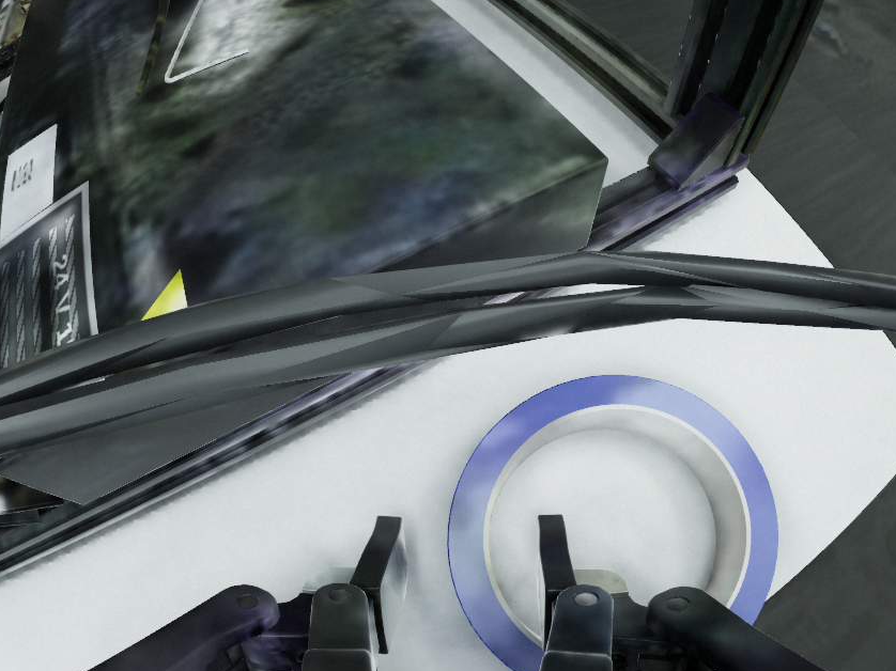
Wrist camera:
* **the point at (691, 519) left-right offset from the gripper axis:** right by 7.3cm
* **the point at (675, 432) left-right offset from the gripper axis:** right by 6.5cm
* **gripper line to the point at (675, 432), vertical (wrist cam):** up by 2.6cm
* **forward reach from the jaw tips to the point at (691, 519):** 1.9cm
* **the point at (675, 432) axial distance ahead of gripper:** 2.0cm
